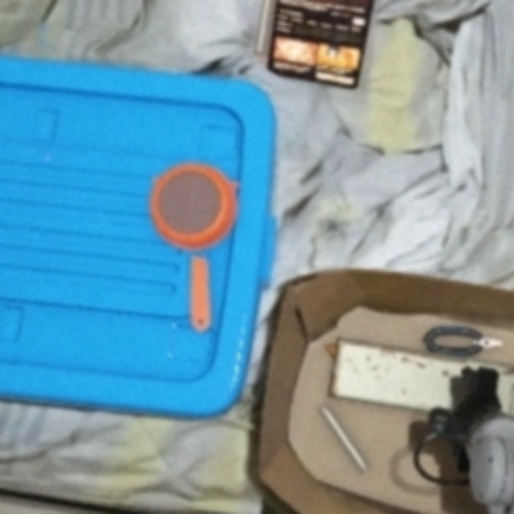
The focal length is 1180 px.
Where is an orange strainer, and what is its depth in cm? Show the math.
Location: (194, 194)
Edge pixels: (149, 199), (235, 214)
Size in the image = √((235 - 149)² + (214 - 199)²) = 87 px
Physical size ≈ 12.8 cm
Distance from the camera = focal length · physical size / size in the image = 1180 · 12.8 / 87 = 173.6 cm
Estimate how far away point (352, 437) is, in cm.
182.3
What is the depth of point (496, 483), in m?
1.363
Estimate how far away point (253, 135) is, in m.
1.806
